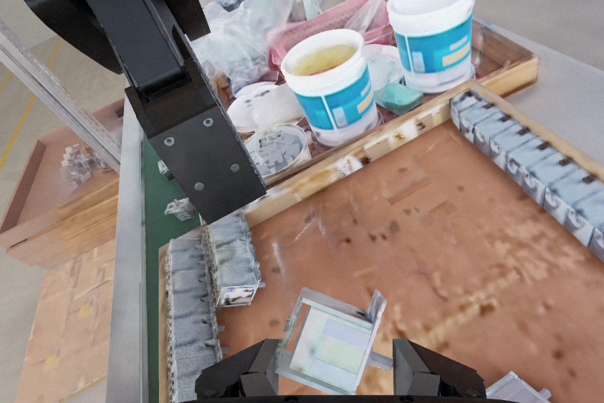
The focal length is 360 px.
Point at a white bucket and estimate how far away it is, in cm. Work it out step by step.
Pixel: (331, 110)
Edge pixels: (298, 102), (368, 71)
Span in the image = sqrt((368 - 298)^2 + (102 - 71)^2) = 77 px
Real span ≈ 11.0 cm
Distance = focal length * real span / span in the image = 360 * 11.0 / 77 = 51.4 cm
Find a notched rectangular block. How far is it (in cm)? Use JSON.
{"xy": [597, 204], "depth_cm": 26.8}
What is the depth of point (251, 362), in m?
0.133
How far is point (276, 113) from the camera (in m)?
0.623
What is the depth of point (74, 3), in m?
0.129
